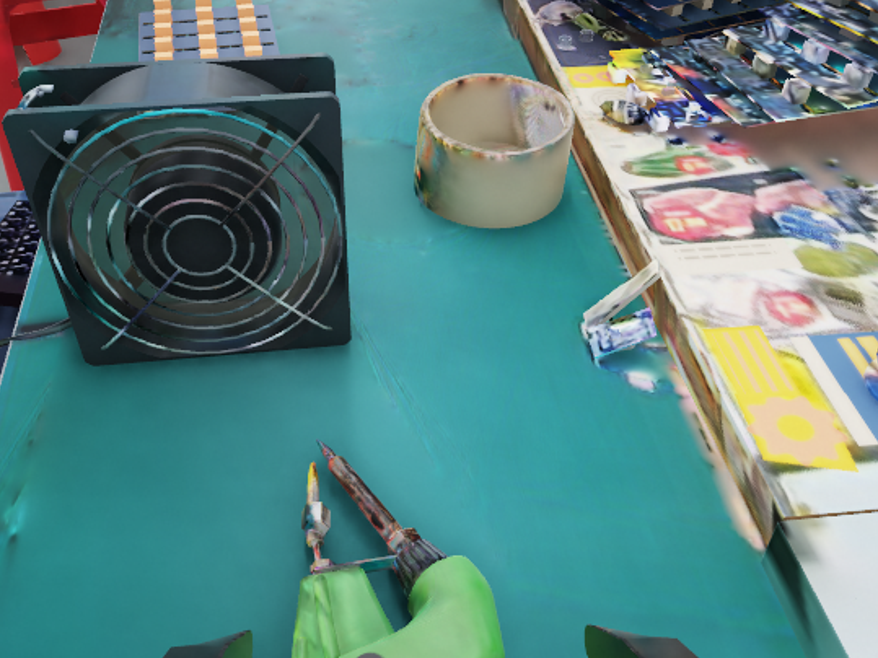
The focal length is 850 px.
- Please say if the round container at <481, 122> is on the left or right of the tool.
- Should be right.
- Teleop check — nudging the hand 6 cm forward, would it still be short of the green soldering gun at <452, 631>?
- No
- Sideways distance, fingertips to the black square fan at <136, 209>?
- About 0.10 m left.
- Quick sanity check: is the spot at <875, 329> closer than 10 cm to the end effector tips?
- No
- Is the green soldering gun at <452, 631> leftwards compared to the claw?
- No
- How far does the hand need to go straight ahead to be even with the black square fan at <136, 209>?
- The black square fan at <136, 209>: 0.10 m.
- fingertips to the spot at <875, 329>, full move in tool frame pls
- Shift 0.21 m right, 0.09 m up and 0.14 m forward.
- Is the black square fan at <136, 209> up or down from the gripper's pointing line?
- Go up.
